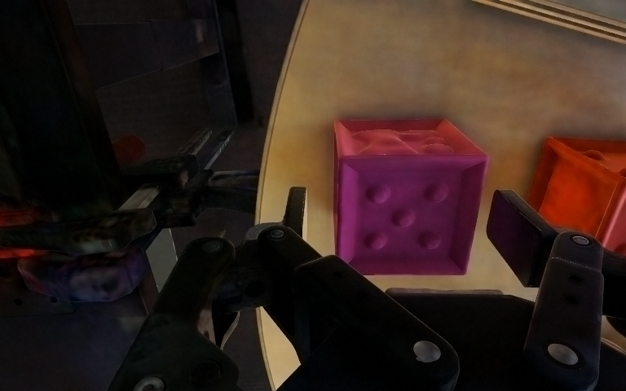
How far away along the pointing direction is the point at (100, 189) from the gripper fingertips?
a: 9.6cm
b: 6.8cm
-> b
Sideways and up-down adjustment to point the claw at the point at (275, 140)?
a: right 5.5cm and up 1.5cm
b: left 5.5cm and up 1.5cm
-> b
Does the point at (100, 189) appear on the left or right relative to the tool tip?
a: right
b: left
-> b
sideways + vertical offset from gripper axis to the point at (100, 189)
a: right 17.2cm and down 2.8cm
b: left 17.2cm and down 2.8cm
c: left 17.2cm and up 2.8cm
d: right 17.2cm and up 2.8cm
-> b
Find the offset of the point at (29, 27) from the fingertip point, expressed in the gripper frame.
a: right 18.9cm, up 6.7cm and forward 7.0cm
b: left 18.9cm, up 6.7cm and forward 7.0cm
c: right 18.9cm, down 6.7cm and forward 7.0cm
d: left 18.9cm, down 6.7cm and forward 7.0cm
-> b
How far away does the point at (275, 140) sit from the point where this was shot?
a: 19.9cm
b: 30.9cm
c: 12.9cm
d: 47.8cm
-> a
